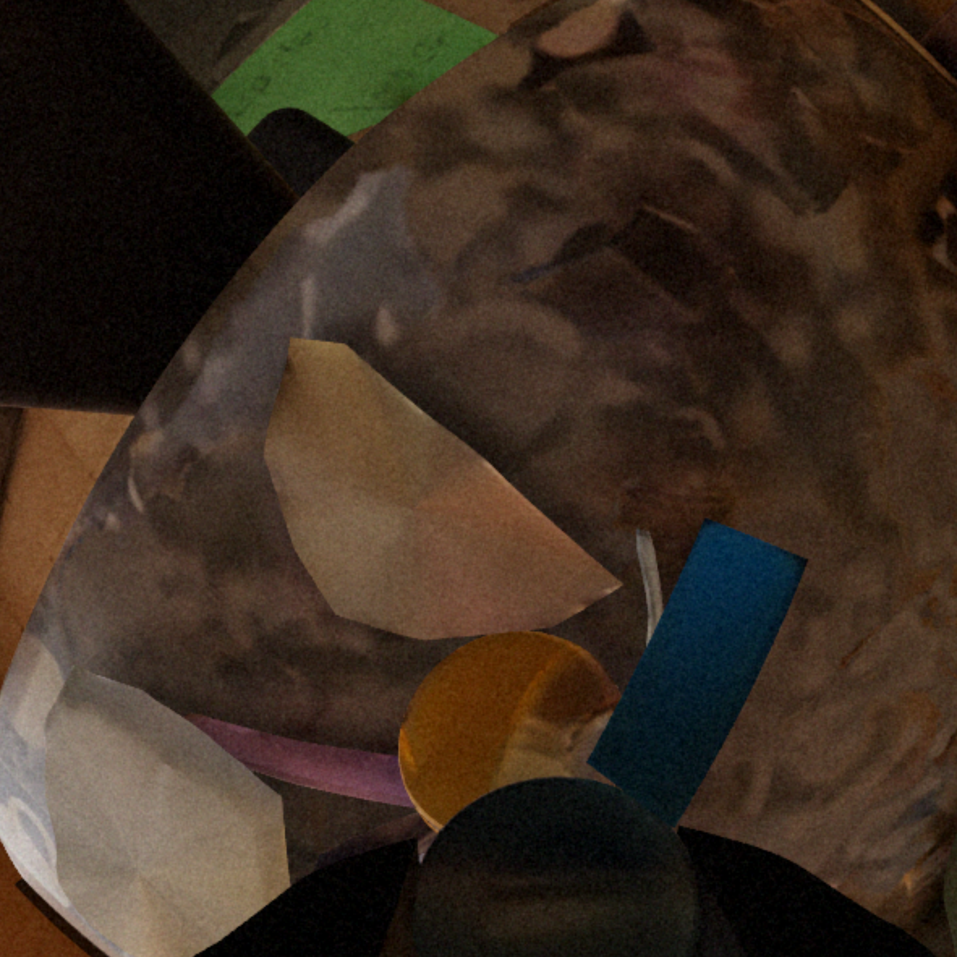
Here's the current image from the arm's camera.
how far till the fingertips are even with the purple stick 74 mm.
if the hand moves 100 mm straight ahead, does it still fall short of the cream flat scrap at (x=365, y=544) Nope.
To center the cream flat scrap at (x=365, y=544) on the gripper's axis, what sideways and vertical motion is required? 48 mm left, then 47 mm up.
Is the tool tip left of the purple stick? Nope.
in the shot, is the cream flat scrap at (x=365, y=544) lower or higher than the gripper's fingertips Higher.
